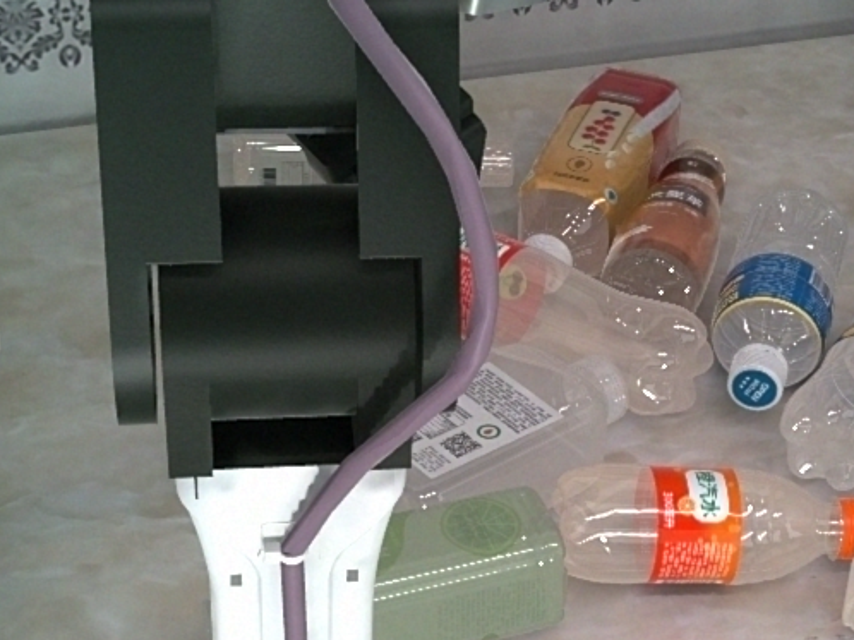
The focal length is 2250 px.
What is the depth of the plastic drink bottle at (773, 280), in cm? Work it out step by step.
Real span ≈ 6.2 cm
Edge pixels: (727, 269), (836, 297)
Span in pixels = √((836 − 727)² + (297 − 269)²) = 113 px
Depth = focal length × real span / span in pixels = 2250 × 6.2 / 113 = 123.5 cm
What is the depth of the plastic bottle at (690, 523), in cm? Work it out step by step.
Real span ≈ 14.4 cm
Edge pixels: (559, 522), (850, 526)
Span in pixels = √((850 − 559)² + (526 − 522)²) = 291 px
Depth = focal length × real span / span in pixels = 2250 × 14.4 / 291 = 111.3 cm
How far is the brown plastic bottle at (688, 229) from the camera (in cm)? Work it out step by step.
Real span ≈ 5.4 cm
Edge pixels: (632, 207), (720, 242)
Span in pixels = √((720 − 632)² + (242 − 207)²) = 95 px
Depth = focal length × real span / span in pixels = 2250 × 5.4 / 95 = 127.9 cm
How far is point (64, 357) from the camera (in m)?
1.225
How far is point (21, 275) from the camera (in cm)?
128.5
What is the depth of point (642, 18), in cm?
154.1
